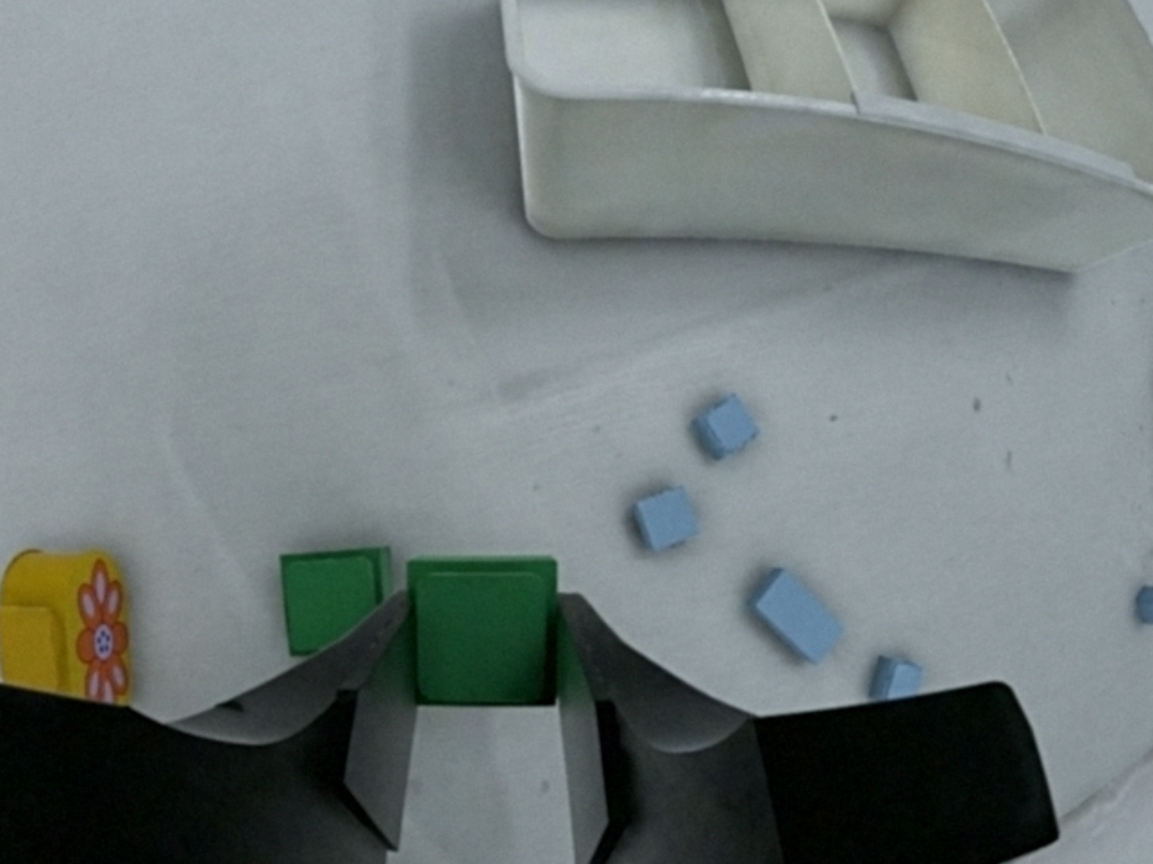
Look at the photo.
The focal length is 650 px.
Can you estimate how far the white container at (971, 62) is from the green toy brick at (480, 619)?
roughly 279 mm
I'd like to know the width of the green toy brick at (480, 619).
That'd be about 30 mm.
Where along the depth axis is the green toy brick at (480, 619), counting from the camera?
Roughly 131 mm.
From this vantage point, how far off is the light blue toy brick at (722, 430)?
Somewhere near 199 mm.
